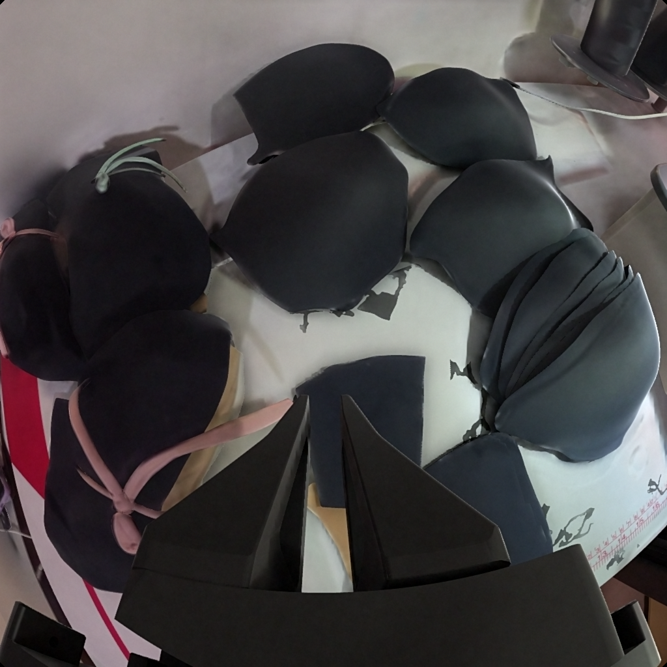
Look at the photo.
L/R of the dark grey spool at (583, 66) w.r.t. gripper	right
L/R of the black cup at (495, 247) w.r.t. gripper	right
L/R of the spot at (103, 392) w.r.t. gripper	left
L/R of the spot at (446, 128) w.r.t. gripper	right
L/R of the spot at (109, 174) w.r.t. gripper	left
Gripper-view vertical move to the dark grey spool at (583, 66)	up
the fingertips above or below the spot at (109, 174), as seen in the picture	below
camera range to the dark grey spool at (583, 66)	17 centimeters
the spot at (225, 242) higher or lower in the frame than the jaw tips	higher
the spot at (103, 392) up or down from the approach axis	down
